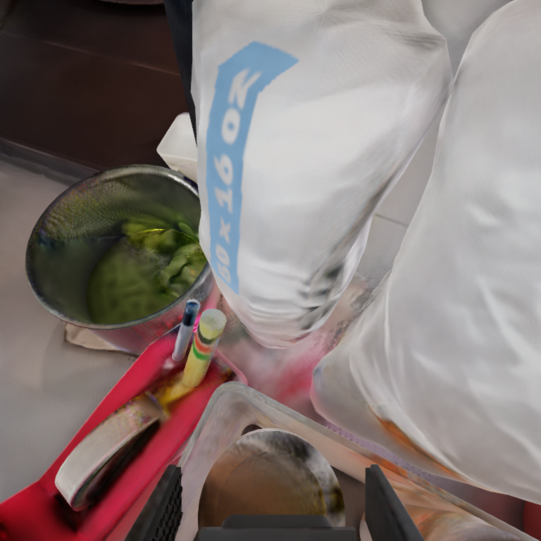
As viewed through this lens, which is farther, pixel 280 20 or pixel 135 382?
pixel 135 382

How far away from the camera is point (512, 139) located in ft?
0.366

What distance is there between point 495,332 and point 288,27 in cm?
14.5

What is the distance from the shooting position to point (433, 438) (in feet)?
0.648

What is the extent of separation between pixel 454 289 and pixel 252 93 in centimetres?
11.3

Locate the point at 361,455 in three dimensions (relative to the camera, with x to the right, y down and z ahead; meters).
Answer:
(0.054, 0.110, 0.211)

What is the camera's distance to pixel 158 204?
360 millimetres

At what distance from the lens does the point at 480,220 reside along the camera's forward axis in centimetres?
12.8

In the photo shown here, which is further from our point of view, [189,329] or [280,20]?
[189,329]

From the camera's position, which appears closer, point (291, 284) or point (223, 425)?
point (291, 284)

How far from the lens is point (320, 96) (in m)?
0.119

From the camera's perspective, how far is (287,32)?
0.460 ft

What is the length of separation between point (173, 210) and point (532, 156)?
311 millimetres

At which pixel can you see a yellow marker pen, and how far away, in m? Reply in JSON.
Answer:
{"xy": [189, 378], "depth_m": 0.242}

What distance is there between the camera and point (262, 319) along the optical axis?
8.95 inches

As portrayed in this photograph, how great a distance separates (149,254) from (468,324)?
1.043 ft

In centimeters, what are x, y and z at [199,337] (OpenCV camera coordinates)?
(-4.2, 4.0, 21.3)

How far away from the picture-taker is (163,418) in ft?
0.809
